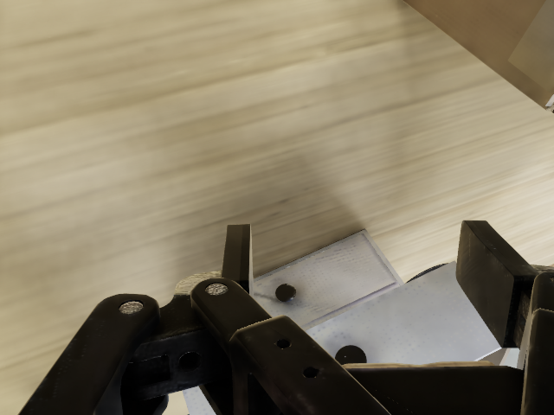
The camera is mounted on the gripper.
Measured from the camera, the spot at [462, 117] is 374 millimetres away.
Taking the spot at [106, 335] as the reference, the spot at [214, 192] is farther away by 223 millimetres.
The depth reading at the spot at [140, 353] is 110 millimetres.
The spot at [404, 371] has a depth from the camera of 95 millimetres.
